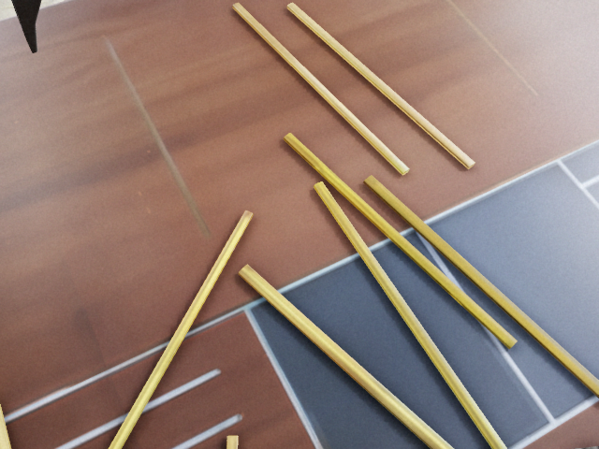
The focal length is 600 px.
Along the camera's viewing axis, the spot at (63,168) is 487 millimeters out.
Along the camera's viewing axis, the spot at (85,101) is 522 millimeters out.
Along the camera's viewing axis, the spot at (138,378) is 407 millimeters out.
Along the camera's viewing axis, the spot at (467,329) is 435 millimeters out.
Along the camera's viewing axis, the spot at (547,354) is 429 millimeters out.
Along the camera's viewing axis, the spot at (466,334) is 434 millimeters out.
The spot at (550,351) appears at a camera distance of 426 millimeters.
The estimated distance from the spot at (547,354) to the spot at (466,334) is 58 millimeters.
